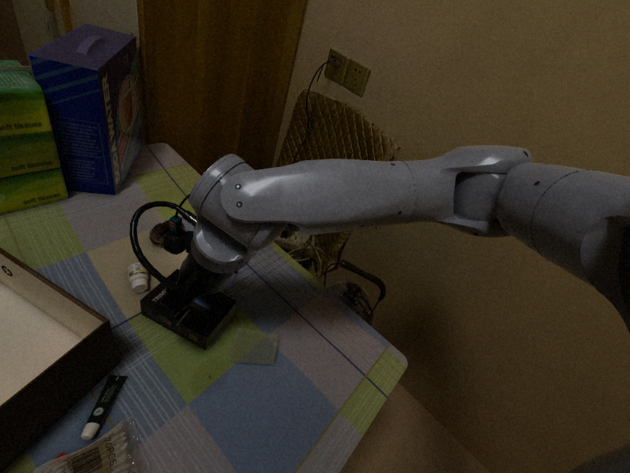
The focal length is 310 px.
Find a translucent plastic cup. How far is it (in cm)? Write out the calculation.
Position in the image: (259, 347)
Opposite edges: (232, 343), (275, 351)
Apparent span = sqrt((275 - 232)**2 + (351 - 343)**2) = 44 px
Physical span ~ 7.0 cm
Depth = focal length * physical span / apparent span = 310 * 7.0 / 44 = 49.3 cm
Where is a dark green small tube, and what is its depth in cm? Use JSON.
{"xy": [101, 406], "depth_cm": 41.0}
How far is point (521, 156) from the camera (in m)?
0.368
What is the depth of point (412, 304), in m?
1.156
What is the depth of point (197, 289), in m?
0.420
